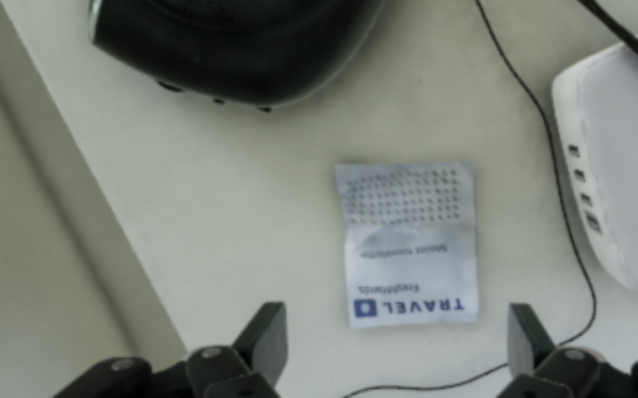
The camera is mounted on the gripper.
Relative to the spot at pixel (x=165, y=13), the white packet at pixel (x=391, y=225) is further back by 3.9 cm.
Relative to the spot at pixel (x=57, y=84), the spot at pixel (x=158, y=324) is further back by 21.8 cm.
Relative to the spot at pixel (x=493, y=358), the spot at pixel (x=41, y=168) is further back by 22.9 cm.
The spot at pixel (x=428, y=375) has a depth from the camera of 23.9 cm.
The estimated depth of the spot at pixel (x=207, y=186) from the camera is 24.3 cm.
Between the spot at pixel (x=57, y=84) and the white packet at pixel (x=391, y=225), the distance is 15.7 cm.
